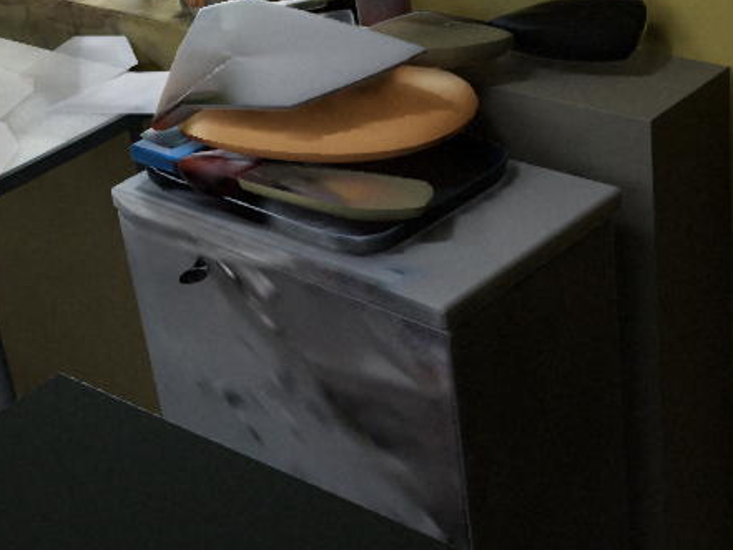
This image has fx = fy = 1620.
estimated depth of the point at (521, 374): 1.88 m
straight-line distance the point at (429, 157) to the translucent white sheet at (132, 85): 0.55 m
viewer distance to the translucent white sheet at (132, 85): 2.37 m
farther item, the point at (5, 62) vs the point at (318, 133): the point at (5, 62)
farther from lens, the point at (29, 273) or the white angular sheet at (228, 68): the point at (29, 273)
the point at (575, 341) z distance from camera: 1.95 m
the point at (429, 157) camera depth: 2.04 m
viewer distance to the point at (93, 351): 3.03 m
